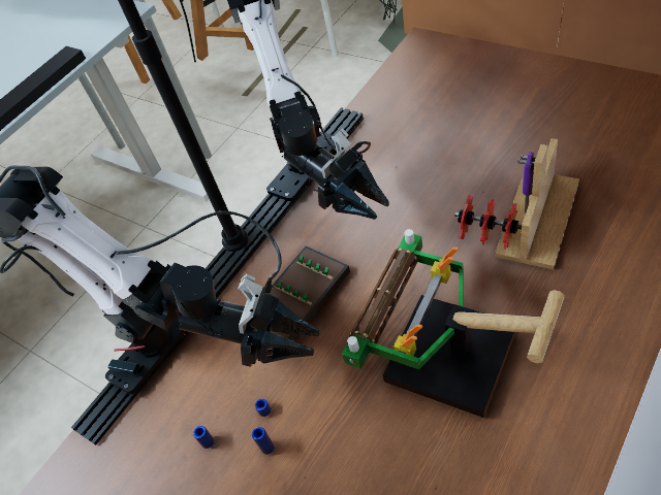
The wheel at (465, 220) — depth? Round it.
1.2 m.

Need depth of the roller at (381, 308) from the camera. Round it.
1.0 m.

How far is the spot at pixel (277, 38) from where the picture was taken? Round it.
1.2 m.

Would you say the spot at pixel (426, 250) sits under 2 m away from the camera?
Yes.

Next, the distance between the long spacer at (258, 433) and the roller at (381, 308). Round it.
0.3 m.

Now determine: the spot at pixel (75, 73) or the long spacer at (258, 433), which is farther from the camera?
The spot at pixel (75, 73).

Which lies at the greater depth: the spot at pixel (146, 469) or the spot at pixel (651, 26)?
The spot at pixel (651, 26).

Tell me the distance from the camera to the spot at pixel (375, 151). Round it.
1.4 m.

